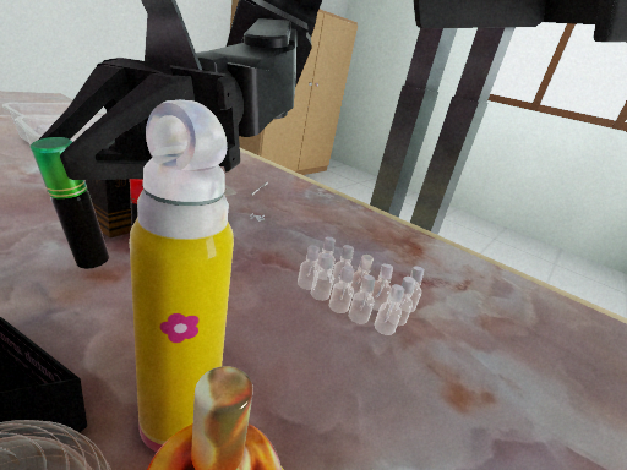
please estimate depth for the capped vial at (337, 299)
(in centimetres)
Around 35.6 centimetres
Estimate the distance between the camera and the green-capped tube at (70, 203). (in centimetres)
Around 19.8 centimetres
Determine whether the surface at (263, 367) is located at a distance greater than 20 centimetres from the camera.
Yes
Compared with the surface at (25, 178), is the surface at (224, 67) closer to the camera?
Yes
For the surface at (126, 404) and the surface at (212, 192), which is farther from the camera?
The surface at (126, 404)
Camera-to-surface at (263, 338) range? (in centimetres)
Around 31.4 centimetres
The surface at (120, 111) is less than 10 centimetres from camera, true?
No
